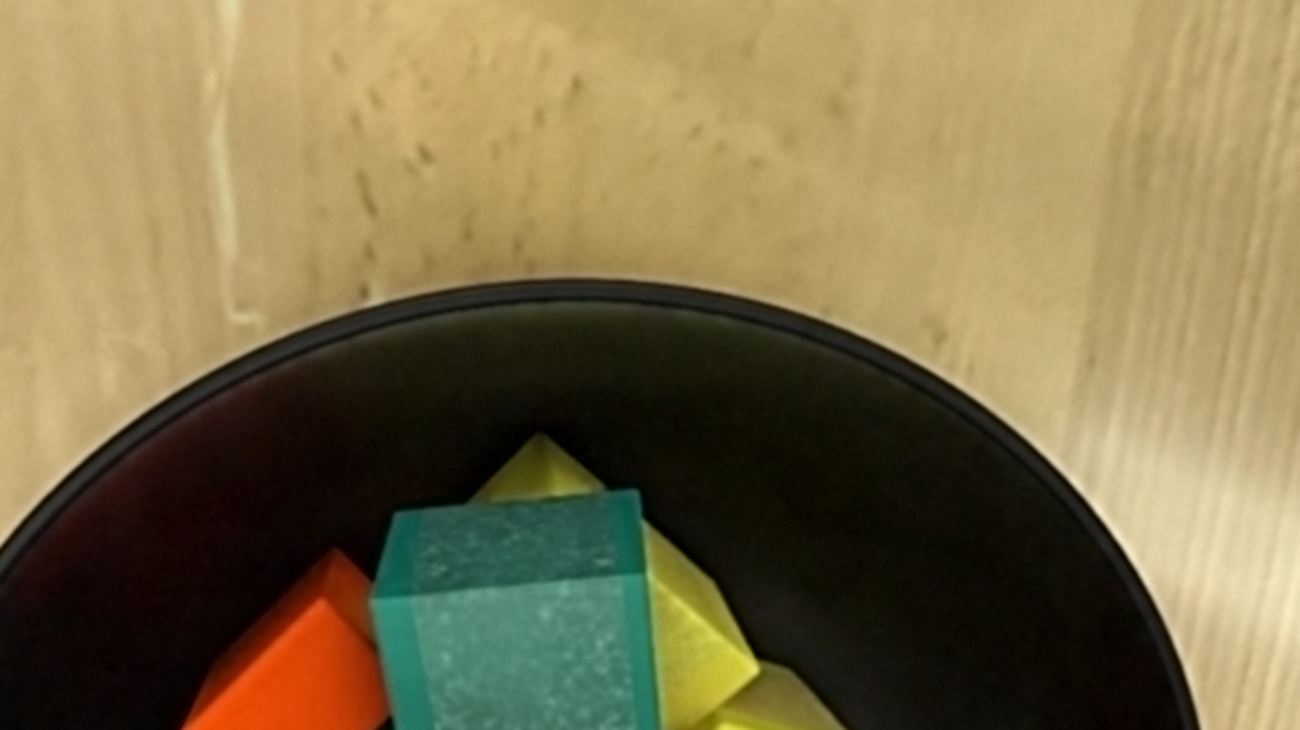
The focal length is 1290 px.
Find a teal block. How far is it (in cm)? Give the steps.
Pixel: (491, 675)
Edges: (383, 671), (654, 646)
Span in the image = sqrt((654 - 383)**2 + (671 - 646)**2) = 272 px
Actual span ~ 3.2 cm
Distance from the camera = focal length * actual span / span in the image = 1290 * 3.2 / 272 = 15.2 cm
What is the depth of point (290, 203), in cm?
19.8
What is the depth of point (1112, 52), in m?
0.204
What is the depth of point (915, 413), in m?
0.160
